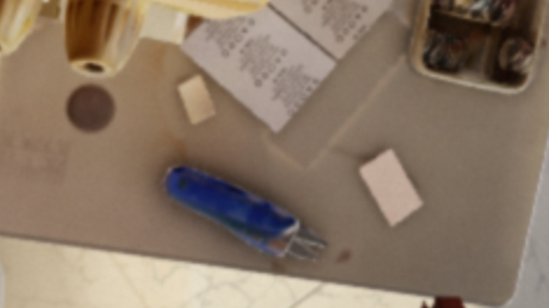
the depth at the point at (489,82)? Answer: 46.0 cm
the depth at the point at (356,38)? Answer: 42.8 cm
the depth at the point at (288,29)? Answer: 41.4 cm
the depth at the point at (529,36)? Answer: 46.1 cm
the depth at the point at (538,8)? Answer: 45.7 cm
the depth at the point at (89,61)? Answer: 20.3 cm
